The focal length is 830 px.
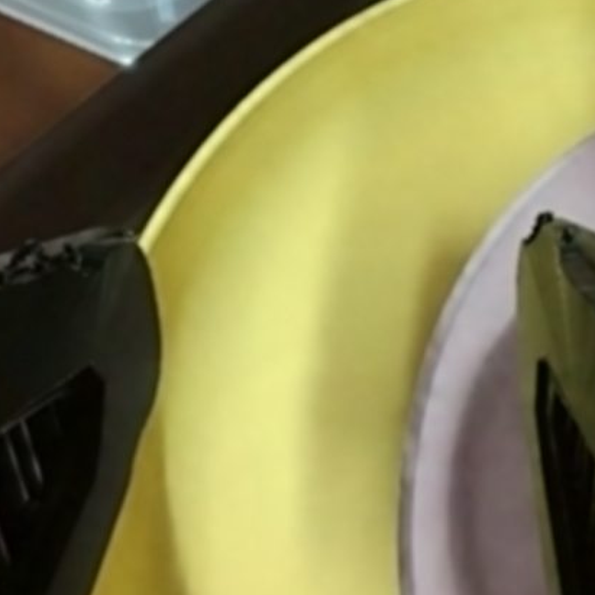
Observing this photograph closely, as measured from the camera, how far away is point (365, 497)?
0.471ft

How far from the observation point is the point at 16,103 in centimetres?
16.7

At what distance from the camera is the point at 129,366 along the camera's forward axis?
0.070 m

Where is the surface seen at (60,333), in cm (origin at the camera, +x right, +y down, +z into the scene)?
(-1.5, 0.2, 5.9)

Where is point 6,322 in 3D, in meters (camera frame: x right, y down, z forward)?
(-0.017, 0.001, 0.054)

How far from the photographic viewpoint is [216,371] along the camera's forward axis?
14.7cm

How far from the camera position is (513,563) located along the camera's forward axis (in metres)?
0.138

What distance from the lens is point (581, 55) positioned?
15.6 centimetres

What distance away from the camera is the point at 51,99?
16.7 centimetres

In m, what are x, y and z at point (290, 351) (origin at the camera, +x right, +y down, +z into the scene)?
(0.000, 0.009, 0.148)

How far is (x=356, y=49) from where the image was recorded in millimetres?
143

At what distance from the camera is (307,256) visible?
0.151 meters
